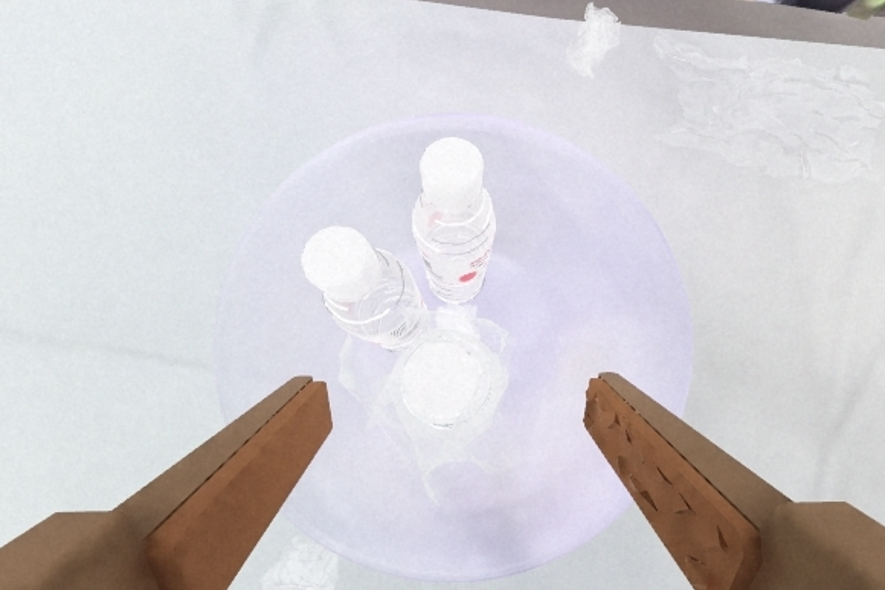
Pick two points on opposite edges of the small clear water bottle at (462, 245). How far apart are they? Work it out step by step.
Actual size ≈ 5.1 cm
Edge pixels: (418, 247), (490, 245)
Size in the image = √((490 − 418)² + (247 − 245)²) = 72 px
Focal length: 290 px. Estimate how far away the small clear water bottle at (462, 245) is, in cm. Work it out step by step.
Depth = focal length × actual size / size in the image = 290 × 5.1 / 72 = 20.5 cm
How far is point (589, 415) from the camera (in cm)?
6.1
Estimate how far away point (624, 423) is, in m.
0.048
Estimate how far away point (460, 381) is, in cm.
12.4
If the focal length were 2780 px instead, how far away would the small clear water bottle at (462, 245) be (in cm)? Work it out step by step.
Depth = focal length × actual size / size in the image = 2780 × 5.1 / 72 = 196.9 cm
